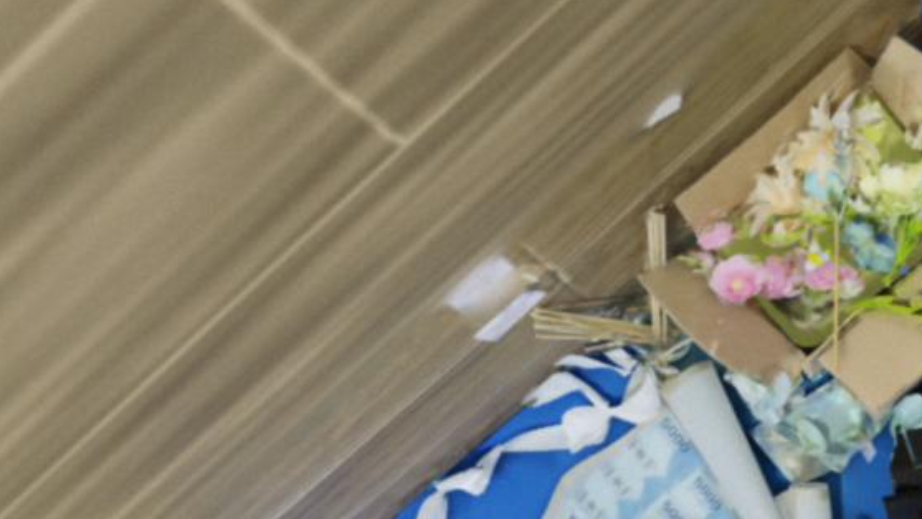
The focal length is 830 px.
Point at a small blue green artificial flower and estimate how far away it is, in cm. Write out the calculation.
Position in the image: (883, 250)
Edge pixels: (842, 232), (891, 262)
Apparent size = √((891 - 842)² + (262 - 232)²) = 57 px
True size ≈ 4.9 cm
Depth = focal length · true size / apparent size = 830 · 4.9 / 57 = 71.4 cm
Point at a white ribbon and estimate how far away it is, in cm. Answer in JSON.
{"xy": [574, 422], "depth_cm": 90.8}
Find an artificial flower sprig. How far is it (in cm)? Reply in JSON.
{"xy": [868, 306], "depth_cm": 73.3}
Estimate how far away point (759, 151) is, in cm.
76.4
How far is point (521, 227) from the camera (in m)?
0.648
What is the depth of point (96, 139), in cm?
37.1
